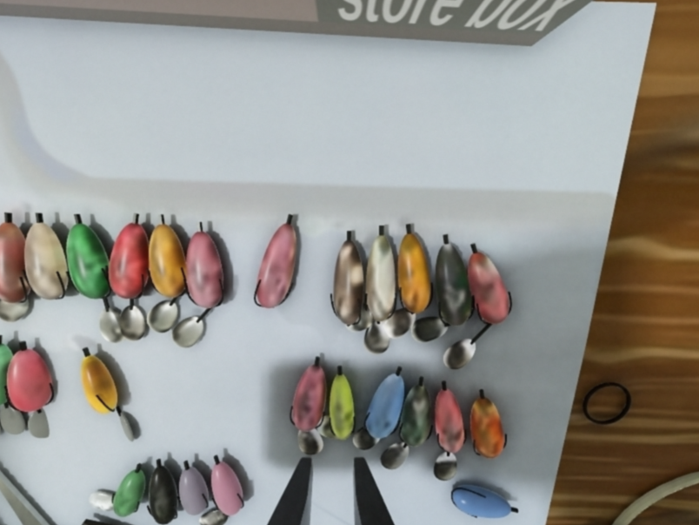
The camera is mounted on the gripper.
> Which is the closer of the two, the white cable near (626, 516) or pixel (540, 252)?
Should be pixel (540, 252).
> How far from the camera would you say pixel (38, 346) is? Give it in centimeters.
It's roughly 13.3 cm from the lens.
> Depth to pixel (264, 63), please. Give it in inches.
Approximately 4.6 in.
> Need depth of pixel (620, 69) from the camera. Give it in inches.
Approximately 4.9 in.
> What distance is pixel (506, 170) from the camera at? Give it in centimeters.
The depth is 12.9 cm.
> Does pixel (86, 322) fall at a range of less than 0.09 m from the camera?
no
